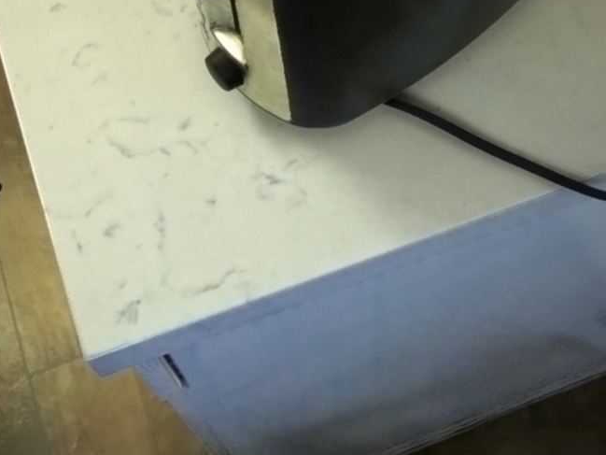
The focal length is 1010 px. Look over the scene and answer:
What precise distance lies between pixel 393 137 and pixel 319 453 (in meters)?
0.672

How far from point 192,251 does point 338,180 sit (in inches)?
4.19

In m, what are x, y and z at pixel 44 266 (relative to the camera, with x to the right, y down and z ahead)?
(-0.414, 0.062, 1.658)

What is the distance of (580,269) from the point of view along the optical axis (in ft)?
3.072

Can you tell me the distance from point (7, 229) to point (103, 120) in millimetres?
1049

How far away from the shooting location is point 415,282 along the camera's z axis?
2.613 feet

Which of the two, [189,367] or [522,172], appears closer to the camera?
[522,172]

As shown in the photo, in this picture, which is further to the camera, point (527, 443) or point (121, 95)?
point (527, 443)

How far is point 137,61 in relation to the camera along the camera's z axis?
0.718 metres

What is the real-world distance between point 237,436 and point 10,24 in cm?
48.3

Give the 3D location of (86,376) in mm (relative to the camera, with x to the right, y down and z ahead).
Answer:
(-331, 227, 1581)

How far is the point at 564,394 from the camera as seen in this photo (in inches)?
59.77

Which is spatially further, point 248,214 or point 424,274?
point 424,274

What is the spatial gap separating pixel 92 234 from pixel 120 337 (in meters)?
0.074

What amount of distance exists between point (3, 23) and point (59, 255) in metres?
0.189

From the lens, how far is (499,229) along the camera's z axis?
68.4 cm

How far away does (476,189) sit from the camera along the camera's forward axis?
662mm

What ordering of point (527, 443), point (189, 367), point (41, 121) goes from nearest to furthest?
point (41, 121) < point (189, 367) < point (527, 443)

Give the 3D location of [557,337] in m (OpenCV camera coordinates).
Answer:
(0.299, 0.130, 1.165)

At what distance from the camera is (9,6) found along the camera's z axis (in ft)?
2.436

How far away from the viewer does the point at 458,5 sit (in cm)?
62.8

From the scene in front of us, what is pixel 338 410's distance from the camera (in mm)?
1091

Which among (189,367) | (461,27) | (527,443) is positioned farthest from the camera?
(527,443)
